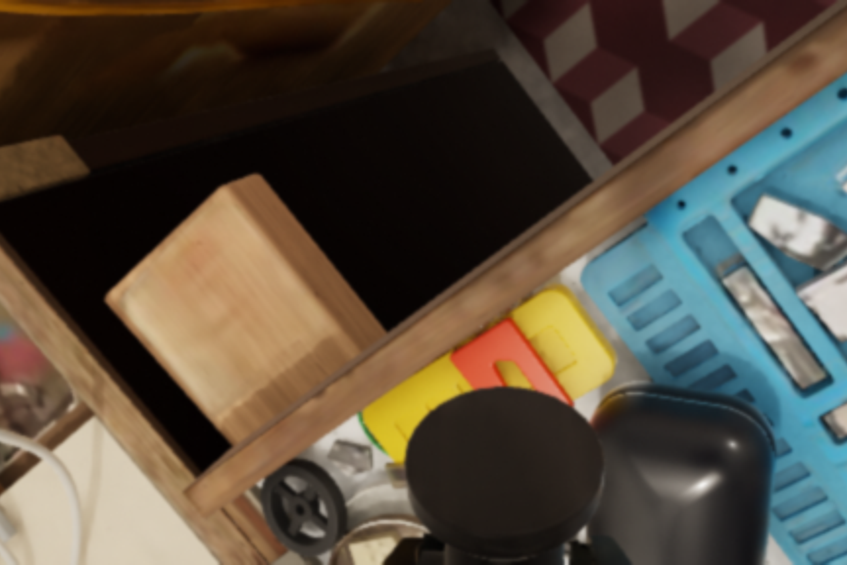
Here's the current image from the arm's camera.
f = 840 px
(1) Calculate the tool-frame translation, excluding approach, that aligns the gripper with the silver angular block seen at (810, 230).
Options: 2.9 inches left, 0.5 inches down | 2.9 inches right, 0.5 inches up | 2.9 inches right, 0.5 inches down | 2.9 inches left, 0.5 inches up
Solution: 2.9 inches right, 0.5 inches down
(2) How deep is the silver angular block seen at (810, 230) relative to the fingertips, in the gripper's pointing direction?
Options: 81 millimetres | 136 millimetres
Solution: 136 millimetres
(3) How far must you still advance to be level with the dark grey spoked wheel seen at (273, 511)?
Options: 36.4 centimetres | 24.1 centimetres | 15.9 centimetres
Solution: 15.9 centimetres
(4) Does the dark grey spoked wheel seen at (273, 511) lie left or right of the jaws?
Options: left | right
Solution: left
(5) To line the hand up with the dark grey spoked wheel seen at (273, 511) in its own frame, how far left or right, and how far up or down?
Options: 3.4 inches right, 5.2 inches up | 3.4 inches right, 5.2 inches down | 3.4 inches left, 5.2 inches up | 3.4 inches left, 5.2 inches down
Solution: 3.4 inches left, 5.2 inches down
